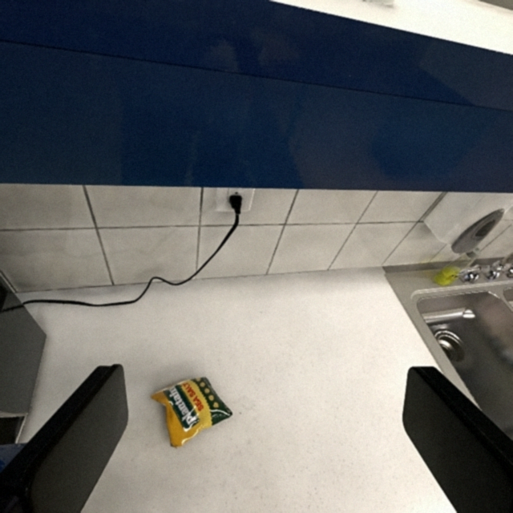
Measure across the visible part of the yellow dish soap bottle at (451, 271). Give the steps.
Physical span ≈ 12.6 cm
Edges: (436, 283), (470, 258)
Span in pixels = sqrt((470 - 436)^2 + (283 - 258)^2) = 42 px
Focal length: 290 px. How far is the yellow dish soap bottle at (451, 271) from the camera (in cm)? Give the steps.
Distance = focal length * physical span / span in pixels = 290 * 12.6 / 42 = 87.0 cm
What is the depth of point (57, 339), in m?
0.62
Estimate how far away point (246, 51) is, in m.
0.10
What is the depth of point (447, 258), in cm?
103.9
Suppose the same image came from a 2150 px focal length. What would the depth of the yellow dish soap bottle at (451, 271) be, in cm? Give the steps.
Distance = focal length * physical span / span in pixels = 2150 * 12.6 / 42 = 645.0 cm
